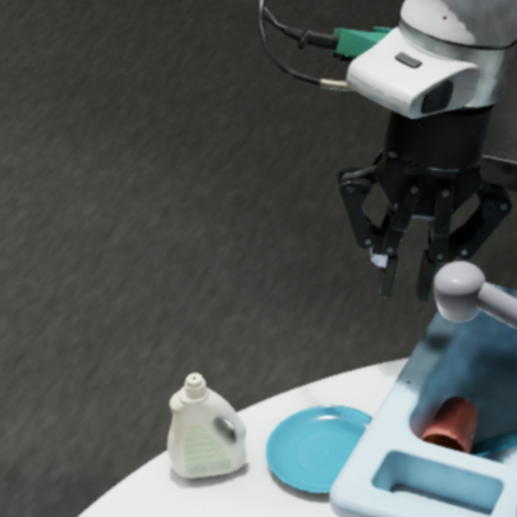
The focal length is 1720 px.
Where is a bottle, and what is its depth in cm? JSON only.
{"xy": [223, 449], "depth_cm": 136.7}
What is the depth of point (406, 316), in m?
3.161
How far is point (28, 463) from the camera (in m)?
2.894
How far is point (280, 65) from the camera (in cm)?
128.3
